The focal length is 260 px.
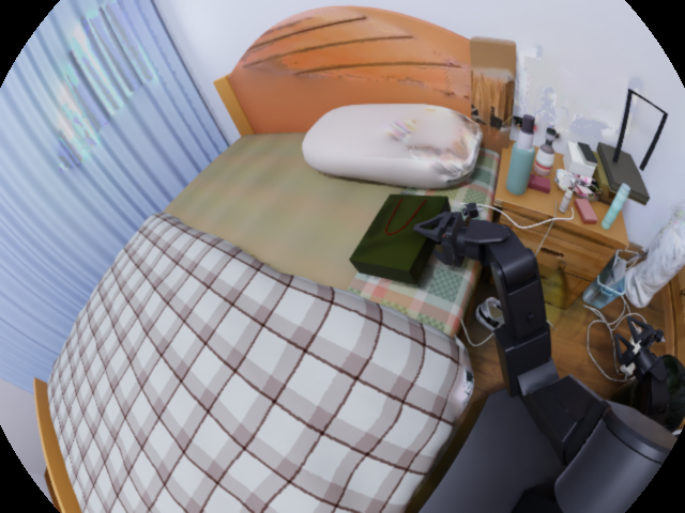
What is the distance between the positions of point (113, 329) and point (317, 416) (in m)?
0.770

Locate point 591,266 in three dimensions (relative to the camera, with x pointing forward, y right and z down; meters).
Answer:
(0.587, 0.813, 0.033)

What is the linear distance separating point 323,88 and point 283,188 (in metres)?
0.503

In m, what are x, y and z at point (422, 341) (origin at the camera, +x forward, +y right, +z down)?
(0.447, 0.145, 0.155)

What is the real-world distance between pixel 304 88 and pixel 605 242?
1309 millimetres

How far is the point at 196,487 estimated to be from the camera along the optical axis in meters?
0.308

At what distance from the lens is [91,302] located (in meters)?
0.747

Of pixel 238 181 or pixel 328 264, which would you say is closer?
pixel 328 264

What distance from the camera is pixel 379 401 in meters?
0.380

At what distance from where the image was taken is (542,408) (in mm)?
264

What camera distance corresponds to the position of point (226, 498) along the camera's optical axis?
0.997ft

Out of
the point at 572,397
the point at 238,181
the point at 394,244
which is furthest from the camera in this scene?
the point at 238,181

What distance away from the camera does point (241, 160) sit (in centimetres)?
125.0

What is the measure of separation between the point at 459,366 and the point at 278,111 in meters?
1.388

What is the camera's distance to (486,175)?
0.742 m

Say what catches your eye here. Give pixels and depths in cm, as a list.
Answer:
- teal bottle (519, 162): 55.8 cm
- bed pillow (352, 144): 76.9 cm
- dark gift bag (392, 250): 53.1 cm
- dark flat box (618, 173): 44.9 cm

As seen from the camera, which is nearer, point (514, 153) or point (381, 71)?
point (514, 153)

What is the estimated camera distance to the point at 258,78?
108.9 centimetres
